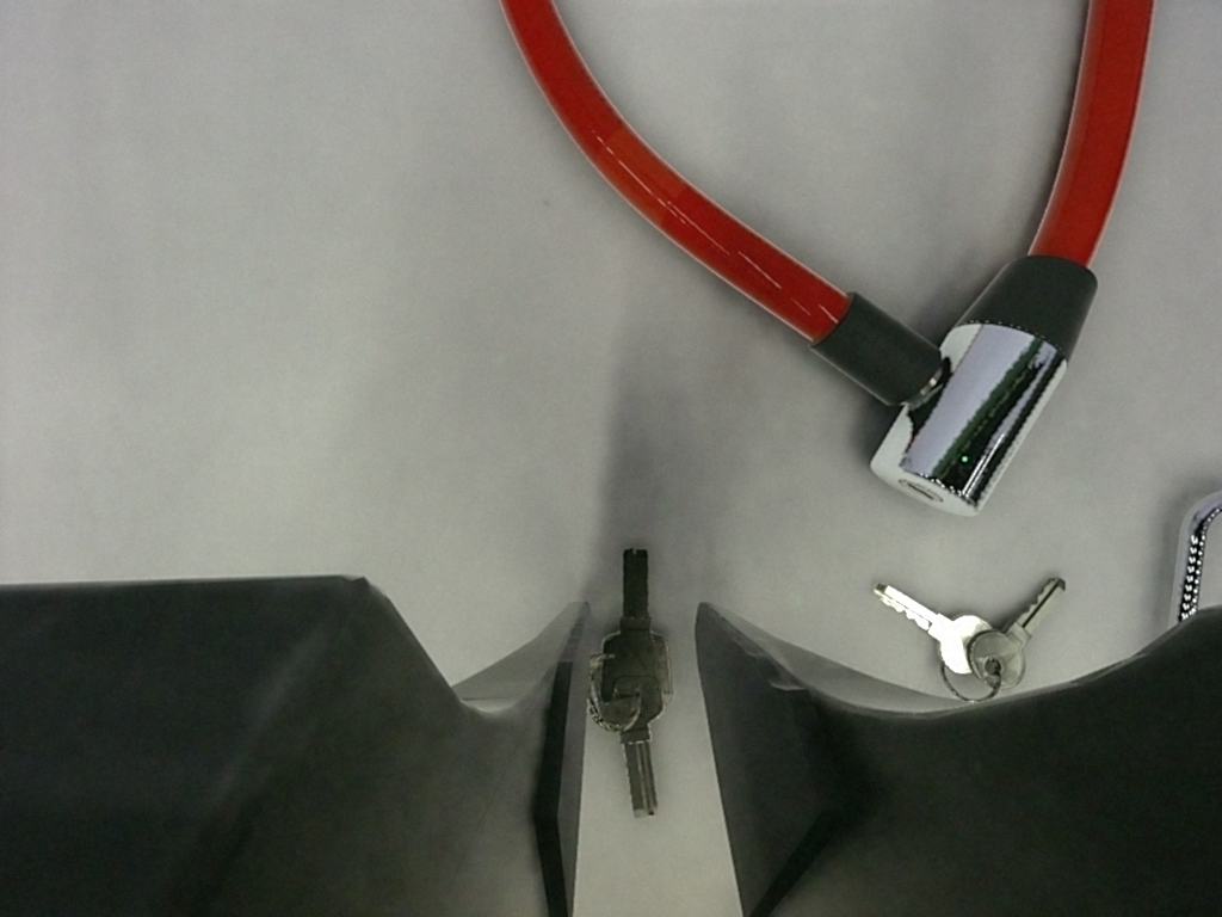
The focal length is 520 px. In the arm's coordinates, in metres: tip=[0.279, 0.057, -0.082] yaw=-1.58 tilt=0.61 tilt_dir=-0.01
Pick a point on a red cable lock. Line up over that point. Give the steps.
Red cable lock: pixel (1040, 301)
Spot straight below the gripper: (637, 583)
Offset right in the image ≈ 0.089 m
Offset up in the image ≈ 0.069 m
Image right, in the arm's axes = (cos(yaw), sin(yaw)) = (cos(-1.58), sin(-1.58)) = (-0.009, -1.000)
Image up, in the arm's axes = (-sin(yaw), cos(yaw)) = (1.000, -0.009)
Move = offset right × image right + offset up × image up = 0.089 × (-0.009, -1.000) + 0.069 × (1.000, -0.009) = (0.068, -0.090) m
New position = tip + move = (0.279, 0.057) + (0.068, -0.090) = (0.347, -0.033) m
Length of the move = √(0.068² + (-0.090)²) = 0.113 m
Lined up to begin with (within 0.02 m)? 0.113 ≥ 0.02, so no
